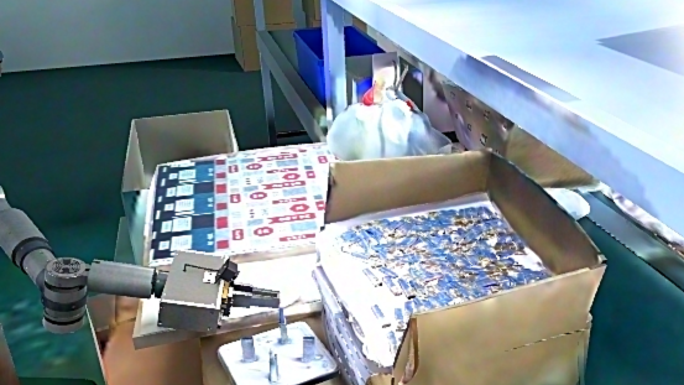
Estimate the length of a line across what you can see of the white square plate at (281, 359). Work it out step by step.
True size ≈ 15.4 cm
Endpoints: (232, 382), (321, 342)
Size in pixels = sqrt((321 - 232)^2 + (382 - 342)^2) = 98 px
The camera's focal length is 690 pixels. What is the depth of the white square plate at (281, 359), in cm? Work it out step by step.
Depth = focal length * true size / size in pixels = 690 * 15.4 / 98 = 108.4 cm
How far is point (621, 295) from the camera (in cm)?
126.2
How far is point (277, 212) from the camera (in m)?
1.504
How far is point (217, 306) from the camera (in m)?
0.985
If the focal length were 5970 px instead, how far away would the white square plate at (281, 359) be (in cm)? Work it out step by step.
Depth = focal length * true size / size in pixels = 5970 * 15.4 / 98 = 938.1 cm
